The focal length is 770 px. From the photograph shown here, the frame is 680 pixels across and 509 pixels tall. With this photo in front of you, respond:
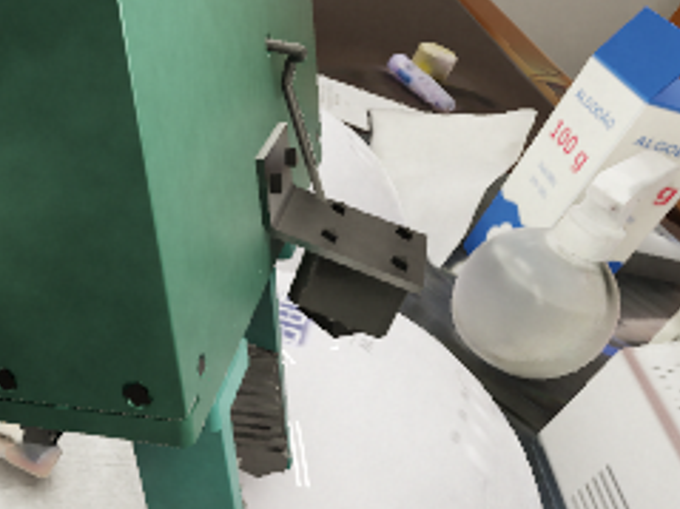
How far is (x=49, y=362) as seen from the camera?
0.422ft

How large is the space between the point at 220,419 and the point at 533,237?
376 millimetres

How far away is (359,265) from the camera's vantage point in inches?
7.17

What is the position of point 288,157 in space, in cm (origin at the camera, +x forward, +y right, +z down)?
(19.5, -1.5, -2.4)

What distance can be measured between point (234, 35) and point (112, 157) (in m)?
0.057

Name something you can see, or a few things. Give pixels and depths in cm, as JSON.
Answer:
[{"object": "clear spray bottle", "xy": [533, 280], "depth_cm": 49.5}]

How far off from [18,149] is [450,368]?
0.885ft

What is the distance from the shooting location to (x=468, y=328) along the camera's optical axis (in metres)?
0.519

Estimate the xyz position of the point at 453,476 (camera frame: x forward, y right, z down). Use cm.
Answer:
(31.7, 3.3, 8.0)

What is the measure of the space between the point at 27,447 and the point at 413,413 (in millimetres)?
152

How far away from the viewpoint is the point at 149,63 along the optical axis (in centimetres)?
11.0

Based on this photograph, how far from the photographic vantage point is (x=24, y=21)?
0.101 metres

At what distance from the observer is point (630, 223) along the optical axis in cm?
56.9

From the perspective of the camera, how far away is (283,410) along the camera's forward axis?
0.250 m

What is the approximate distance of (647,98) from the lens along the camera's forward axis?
1.686ft
